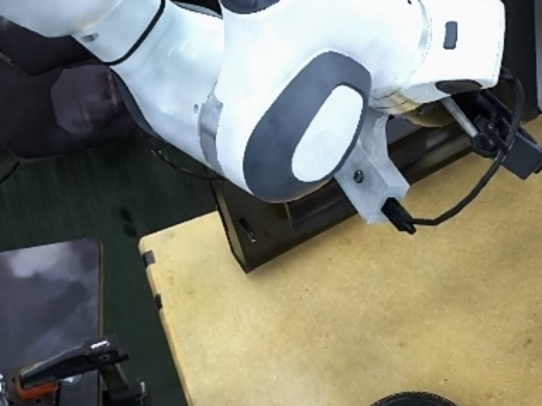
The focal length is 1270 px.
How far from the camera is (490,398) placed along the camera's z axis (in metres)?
1.245

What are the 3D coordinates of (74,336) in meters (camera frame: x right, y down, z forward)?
(-0.189, 0.128, 1.234)

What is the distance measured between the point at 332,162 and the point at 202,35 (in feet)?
0.429

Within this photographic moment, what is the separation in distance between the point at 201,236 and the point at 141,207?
39.92 inches

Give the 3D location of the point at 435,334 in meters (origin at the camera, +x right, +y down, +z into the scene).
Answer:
(0.169, 0.136, 1.301)

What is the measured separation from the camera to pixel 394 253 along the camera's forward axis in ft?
4.505

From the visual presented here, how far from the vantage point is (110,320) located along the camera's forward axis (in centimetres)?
227.9

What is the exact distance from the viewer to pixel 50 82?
2.431m

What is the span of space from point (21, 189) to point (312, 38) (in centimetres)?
177.2

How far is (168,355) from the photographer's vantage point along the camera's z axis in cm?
221.2

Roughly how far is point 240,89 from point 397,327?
21.69 inches

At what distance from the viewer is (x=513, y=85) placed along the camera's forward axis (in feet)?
2.957

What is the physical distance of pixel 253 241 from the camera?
4.387 feet

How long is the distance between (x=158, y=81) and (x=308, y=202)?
49.8 cm

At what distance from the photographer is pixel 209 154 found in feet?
2.819

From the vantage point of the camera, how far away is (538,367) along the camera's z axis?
1.258 m

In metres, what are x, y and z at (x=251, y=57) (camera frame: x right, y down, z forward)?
(-0.012, -0.094, 0.814)

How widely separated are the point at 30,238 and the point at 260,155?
1667mm
